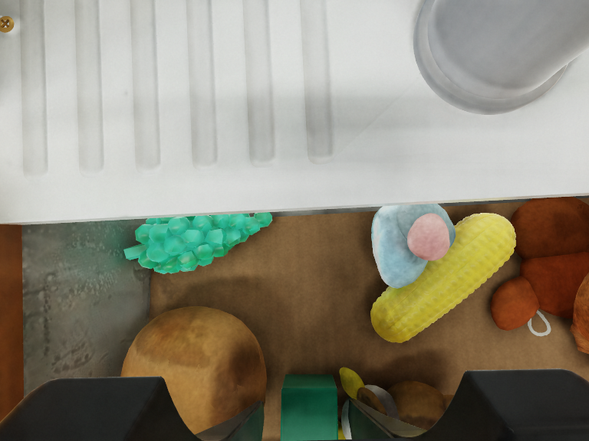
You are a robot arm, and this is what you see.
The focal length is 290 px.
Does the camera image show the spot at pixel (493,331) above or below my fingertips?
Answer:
Above
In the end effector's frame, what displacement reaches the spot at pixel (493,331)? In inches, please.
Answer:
Right by 4 inches / up by 0 inches / forward by 1 inch
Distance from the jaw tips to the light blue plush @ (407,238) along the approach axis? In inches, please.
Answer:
About 1 inch
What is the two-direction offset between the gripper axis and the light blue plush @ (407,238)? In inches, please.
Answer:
Right by 2 inches / up by 3 inches
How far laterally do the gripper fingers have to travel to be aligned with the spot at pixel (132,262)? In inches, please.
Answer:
Left by 4 inches
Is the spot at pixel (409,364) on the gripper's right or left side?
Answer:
Right
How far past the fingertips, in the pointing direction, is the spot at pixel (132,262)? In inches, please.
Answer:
About 2 inches
